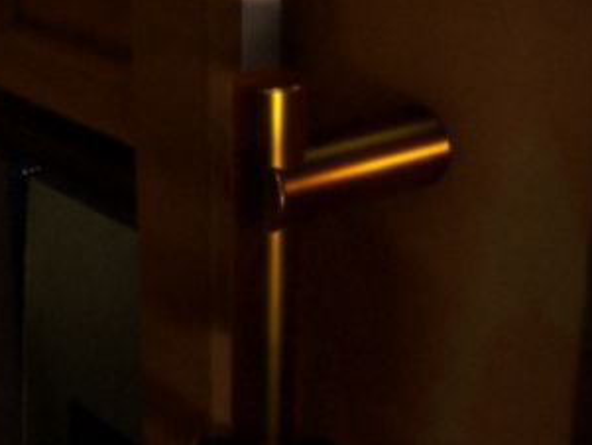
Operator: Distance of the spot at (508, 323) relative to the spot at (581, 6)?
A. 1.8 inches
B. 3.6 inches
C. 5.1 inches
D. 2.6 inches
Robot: A
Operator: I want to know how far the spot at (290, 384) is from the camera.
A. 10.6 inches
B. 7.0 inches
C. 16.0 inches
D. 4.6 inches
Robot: B
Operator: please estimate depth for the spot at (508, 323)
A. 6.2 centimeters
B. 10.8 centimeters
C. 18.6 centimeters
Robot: C
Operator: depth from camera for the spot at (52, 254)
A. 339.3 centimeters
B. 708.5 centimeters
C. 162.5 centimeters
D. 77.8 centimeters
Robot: D
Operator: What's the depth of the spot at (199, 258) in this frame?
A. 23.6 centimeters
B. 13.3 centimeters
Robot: A
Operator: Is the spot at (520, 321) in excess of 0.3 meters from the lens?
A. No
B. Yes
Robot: A
